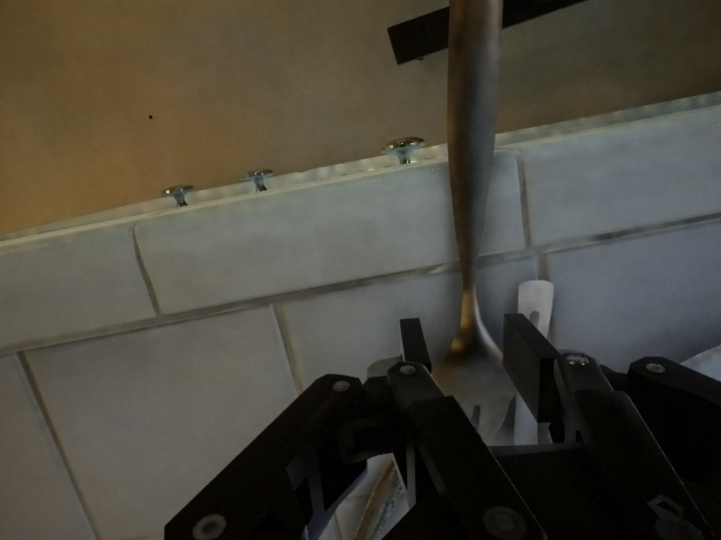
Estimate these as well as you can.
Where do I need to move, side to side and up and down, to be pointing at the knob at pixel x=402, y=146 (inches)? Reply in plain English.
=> For the TCP to aim directly at the knob at pixel x=402, y=146, the required in-plane correction is 0.5 inches left and 2.7 inches up.
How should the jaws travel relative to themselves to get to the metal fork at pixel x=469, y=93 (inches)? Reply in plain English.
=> For the jaws to reach the metal fork at pixel x=469, y=93, they need to travel 0.1 inches right, 3.5 inches up and 0.7 inches forward.
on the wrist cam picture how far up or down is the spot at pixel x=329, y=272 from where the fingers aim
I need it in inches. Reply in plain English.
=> In tool coordinates, the vertical delta from the gripper's pointing axis to the spot at pixel x=329, y=272 is 0.8 inches up.
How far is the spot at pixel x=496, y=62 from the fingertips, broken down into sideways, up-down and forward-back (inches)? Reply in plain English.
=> In the end effector's own frame, reaching the spot at pixel x=496, y=62 takes a move of 0.5 inches right, 3.9 inches up and 0.7 inches forward.
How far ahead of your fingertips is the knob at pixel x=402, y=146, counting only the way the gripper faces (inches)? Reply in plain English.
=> In the pointing direction, the distance still to close between the jaws and the knob at pixel x=402, y=146 is 5.8 inches.
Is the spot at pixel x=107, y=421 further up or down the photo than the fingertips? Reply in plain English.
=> The spot at pixel x=107, y=421 is further down in the photo.
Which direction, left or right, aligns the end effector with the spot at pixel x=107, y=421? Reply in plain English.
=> Relative to the gripper, the spot at pixel x=107, y=421 is on the left.
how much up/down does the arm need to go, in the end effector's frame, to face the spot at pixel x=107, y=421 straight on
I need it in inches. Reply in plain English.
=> For the arm to point straight at the spot at pixel x=107, y=421, its up/down shift in the gripper's own frame is 1.9 inches down.
